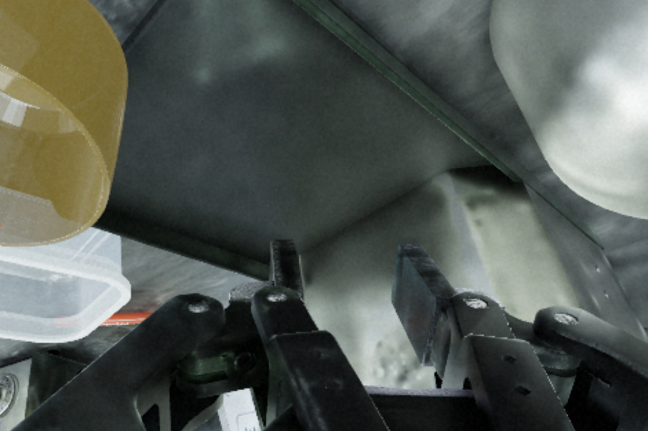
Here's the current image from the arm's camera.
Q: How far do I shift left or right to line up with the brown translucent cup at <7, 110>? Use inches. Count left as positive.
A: +6.4
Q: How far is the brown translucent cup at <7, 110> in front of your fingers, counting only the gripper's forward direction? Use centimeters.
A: 13.2
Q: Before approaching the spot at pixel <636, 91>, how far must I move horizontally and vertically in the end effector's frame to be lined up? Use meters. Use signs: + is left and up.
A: -0.113, +0.051
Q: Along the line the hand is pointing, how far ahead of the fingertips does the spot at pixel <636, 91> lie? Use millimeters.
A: 45
